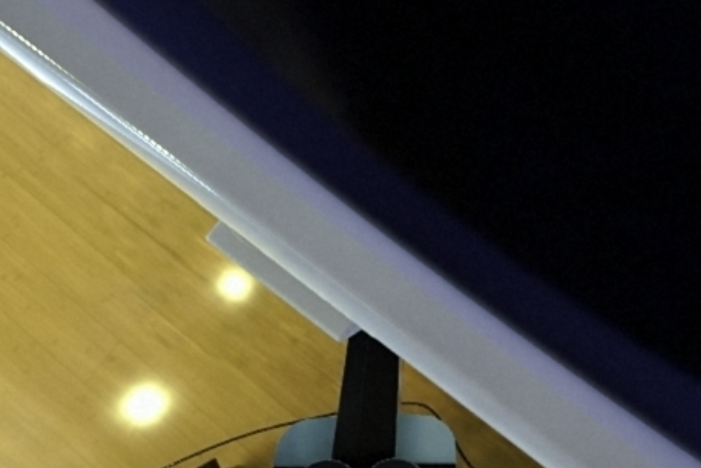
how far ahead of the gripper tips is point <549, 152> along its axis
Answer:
185 millimeters
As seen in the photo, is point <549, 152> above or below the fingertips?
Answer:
above
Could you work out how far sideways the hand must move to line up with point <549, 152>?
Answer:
90 millimeters to the right
